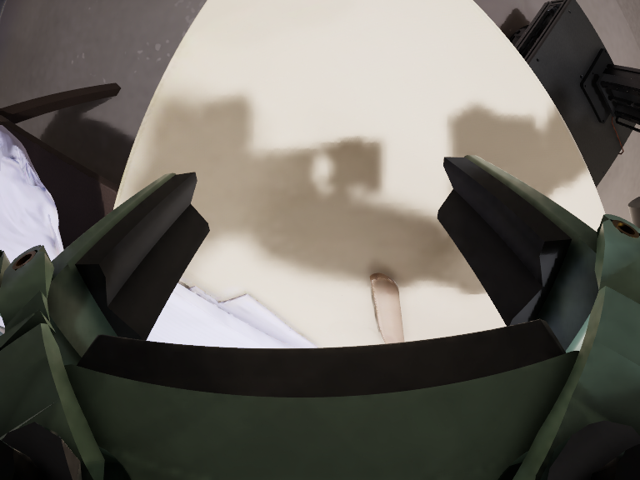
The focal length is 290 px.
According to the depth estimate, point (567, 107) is 54 centimetres from the camera.
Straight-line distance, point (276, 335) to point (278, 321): 2 centimetres.
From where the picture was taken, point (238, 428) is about 2 centimetres away.
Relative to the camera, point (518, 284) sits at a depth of 5 centimetres.
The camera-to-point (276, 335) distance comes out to 26 centimetres.
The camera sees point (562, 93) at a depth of 53 centimetres.
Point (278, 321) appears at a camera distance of 25 centimetres.
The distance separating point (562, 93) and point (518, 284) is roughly 90 centimetres.
